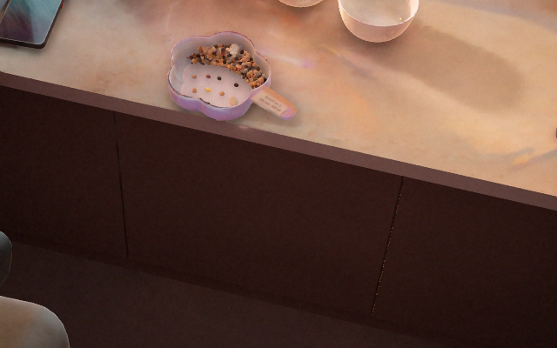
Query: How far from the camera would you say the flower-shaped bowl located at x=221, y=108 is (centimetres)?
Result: around 150 cm
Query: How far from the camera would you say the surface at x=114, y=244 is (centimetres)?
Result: around 215 cm
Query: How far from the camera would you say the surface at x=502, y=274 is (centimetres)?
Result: around 192 cm
